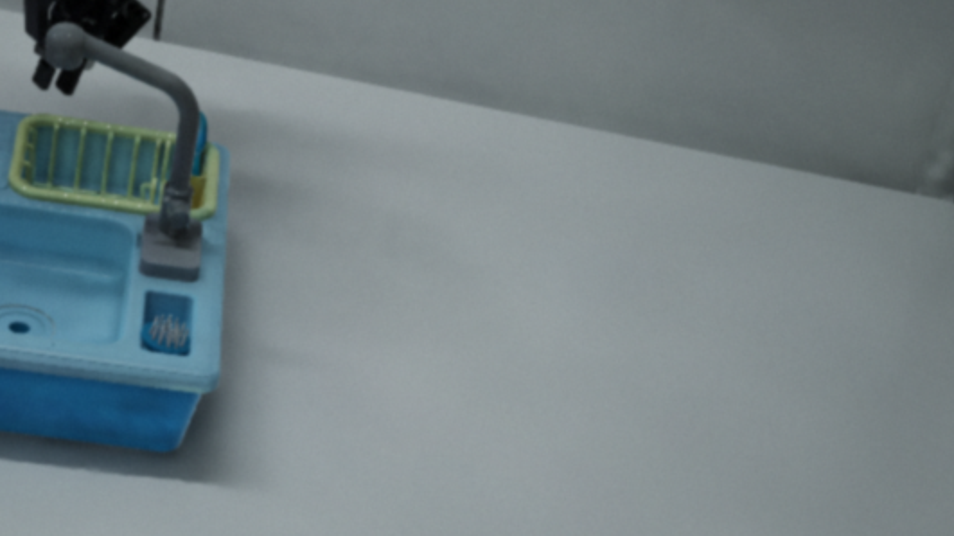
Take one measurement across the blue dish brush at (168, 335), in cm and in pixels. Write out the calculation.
Real size: about 3.9 cm
Edge pixels: (140, 335), (188, 335)
Apparent size = 188 - 140 = 48 px
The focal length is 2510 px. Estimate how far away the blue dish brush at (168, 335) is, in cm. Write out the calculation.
Distance from the camera = focal length * real size / apparent size = 2510 * 3.9 / 48 = 203.9 cm
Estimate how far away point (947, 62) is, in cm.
261.0
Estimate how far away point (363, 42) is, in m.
2.652
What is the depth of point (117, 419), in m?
2.032
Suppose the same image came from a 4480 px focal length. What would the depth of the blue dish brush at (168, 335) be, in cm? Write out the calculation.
Distance from the camera = focal length * real size / apparent size = 4480 * 3.9 / 48 = 364.0 cm
